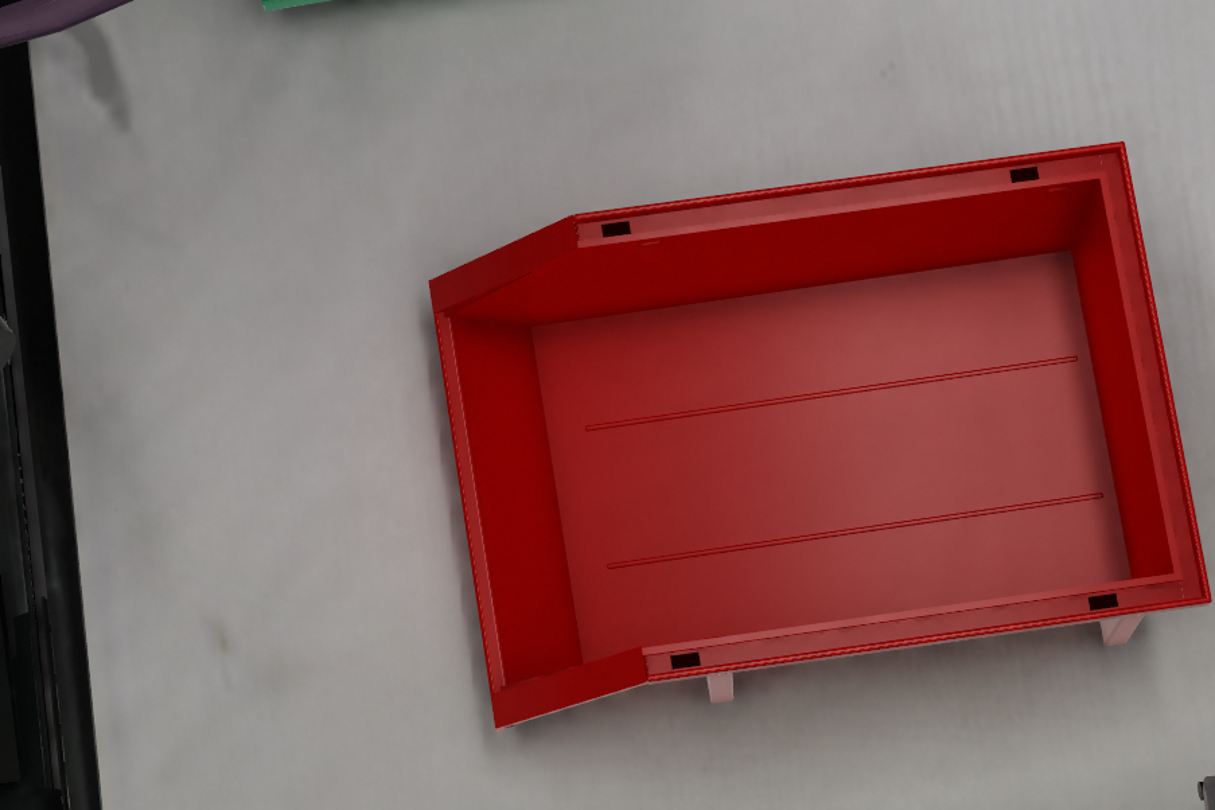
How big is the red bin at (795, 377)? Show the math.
True size ≈ 18.9 cm
Edges: (458, 485), (1170, 382)
Apparent size = sqrt((1170 - 458)^2 + (485 - 382)^2) = 719 px
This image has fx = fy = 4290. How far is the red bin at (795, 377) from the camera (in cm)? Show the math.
Distance = focal length * true size / apparent size = 4290 * 18.9 / 719 = 112.8 cm
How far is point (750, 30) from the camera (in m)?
1.179
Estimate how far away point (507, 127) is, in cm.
117.2
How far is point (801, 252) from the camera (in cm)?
112.2
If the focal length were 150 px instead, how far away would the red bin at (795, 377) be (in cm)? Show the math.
Distance = focal length * true size / apparent size = 150 * 18.9 / 719 = 3.9 cm
